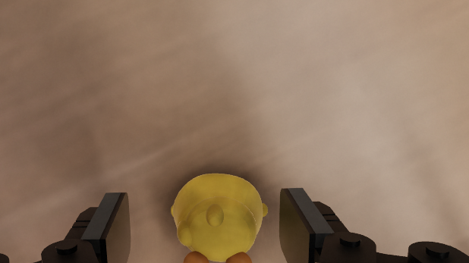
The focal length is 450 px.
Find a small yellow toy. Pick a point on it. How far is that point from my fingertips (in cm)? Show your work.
Where the fingertips would meet: pixel (205, 220), depth ≈ 15.2 cm
Small yellow toy: pixel (207, 226), depth ≈ 15.1 cm
Ahead = object depth - fingertip depth = 15.1 - 15.2 = -0.1 cm
Right of the fingertips ≈ 0.1 cm
Down from the fingertips ≈ 0.2 cm
Total distance = √(ahead² + right² + down²) = √((-0.1)² + 0.1² + 0.2²) = 0.2 cm
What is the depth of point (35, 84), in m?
0.179
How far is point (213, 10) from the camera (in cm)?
17.5
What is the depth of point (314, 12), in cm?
17.5
